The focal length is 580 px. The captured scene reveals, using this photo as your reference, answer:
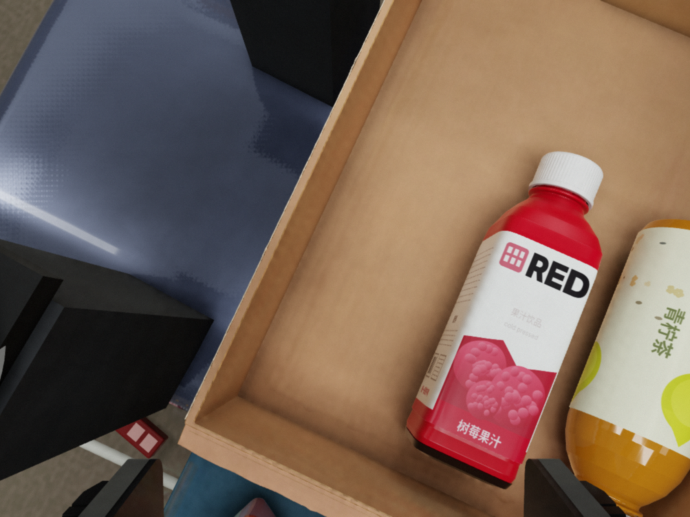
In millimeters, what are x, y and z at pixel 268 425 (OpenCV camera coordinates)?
(-43, 93, 320)

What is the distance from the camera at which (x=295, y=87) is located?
86.5cm

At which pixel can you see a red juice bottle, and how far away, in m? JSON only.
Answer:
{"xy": [497, 338], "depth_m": 0.309}

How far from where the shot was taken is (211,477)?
14.25 inches

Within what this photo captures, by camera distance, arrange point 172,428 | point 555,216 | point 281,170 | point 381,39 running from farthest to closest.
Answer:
point 172,428 > point 281,170 > point 555,216 > point 381,39

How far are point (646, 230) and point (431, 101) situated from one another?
0.157 metres

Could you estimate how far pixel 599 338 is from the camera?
338mm

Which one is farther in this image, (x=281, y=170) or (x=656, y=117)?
(x=281, y=170)

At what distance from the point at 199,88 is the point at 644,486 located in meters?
0.773

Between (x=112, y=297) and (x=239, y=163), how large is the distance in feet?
1.223

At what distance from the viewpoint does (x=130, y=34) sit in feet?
2.871

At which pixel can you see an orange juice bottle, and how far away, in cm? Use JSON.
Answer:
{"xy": [648, 437], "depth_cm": 29.7}

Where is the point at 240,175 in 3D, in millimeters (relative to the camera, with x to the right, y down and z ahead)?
(-153, -122, 848)

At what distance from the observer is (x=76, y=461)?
1.055 m

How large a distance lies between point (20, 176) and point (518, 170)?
0.755 meters

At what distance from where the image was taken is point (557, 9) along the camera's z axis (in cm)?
39.8

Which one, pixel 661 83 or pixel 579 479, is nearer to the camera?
pixel 579 479

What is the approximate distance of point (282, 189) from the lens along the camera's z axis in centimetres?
84.6

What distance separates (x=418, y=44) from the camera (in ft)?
1.294
